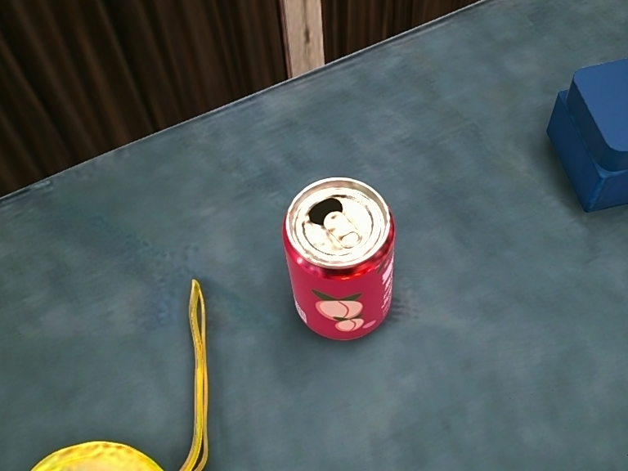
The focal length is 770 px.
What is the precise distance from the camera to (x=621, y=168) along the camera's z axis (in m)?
0.408

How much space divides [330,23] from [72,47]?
324mm

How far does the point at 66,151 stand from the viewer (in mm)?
901

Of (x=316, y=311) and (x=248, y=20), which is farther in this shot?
(x=248, y=20)

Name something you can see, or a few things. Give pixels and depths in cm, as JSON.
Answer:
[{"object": "red drink can", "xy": [356, 242], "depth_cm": 34.9}]

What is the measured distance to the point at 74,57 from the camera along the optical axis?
80.4cm

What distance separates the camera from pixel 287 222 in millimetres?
353

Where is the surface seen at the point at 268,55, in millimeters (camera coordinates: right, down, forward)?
(-55, -218, 935)

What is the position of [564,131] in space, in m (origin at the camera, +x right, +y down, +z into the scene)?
(0.144, -0.060, 0.443)

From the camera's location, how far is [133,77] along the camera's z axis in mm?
863

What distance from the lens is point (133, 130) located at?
3.042 ft

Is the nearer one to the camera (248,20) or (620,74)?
(620,74)

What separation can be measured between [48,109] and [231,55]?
0.215m

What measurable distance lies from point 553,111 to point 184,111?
1.893ft

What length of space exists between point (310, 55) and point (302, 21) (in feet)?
0.200

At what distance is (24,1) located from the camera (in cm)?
72.8

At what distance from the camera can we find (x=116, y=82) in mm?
856

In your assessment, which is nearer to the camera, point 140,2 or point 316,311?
point 316,311
